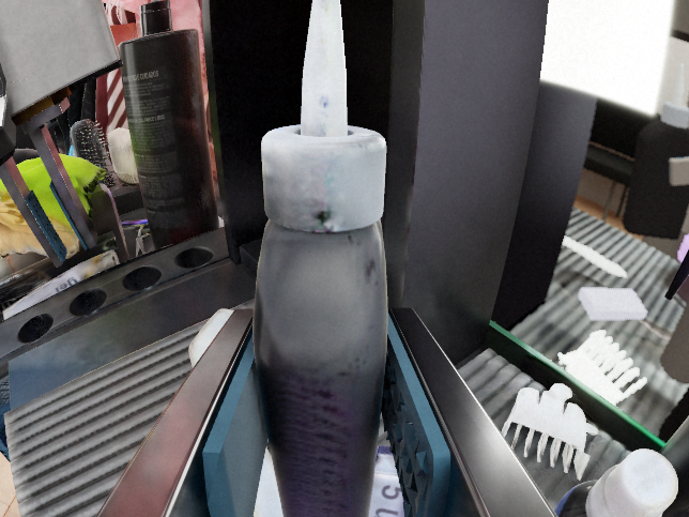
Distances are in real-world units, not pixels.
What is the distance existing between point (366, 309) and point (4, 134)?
21.3 centimetres

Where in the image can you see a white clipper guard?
(551,408)

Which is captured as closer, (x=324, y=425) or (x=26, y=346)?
(x=324, y=425)

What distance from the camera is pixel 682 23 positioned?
0.365 ft

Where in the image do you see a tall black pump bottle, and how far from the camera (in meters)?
[159,154], 0.372 meters

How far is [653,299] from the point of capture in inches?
6.31

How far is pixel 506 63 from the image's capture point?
15.6cm

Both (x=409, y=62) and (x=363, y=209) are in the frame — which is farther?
(x=409, y=62)

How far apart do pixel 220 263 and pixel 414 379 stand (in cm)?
34.1

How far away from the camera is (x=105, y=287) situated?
1.131 feet

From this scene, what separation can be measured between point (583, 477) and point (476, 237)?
0.14 m

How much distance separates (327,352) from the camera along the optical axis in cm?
6.0

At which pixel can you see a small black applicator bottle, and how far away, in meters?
(318, 377), 0.060 meters

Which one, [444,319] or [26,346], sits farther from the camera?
[26,346]

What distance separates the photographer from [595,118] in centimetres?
16.0

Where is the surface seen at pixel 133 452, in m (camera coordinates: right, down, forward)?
(-0.117, 0.103, 0.193)

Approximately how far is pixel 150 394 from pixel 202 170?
24.8 centimetres

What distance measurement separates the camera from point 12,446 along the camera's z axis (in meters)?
0.18

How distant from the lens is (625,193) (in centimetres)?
16.0

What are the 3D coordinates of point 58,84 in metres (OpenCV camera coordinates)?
(-0.159, -0.102, 0.186)
